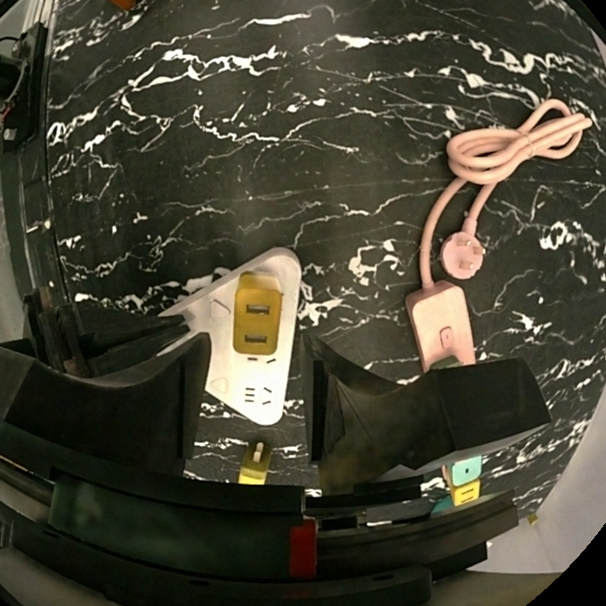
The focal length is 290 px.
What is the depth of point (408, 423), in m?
0.037
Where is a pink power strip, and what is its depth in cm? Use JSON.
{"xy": [442, 322], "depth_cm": 18.8}
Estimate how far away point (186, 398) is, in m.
0.102
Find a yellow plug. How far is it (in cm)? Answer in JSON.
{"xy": [250, 322], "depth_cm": 15.8}
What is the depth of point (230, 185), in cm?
22.3
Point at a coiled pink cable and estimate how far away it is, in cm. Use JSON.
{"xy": [521, 141], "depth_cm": 14.4}
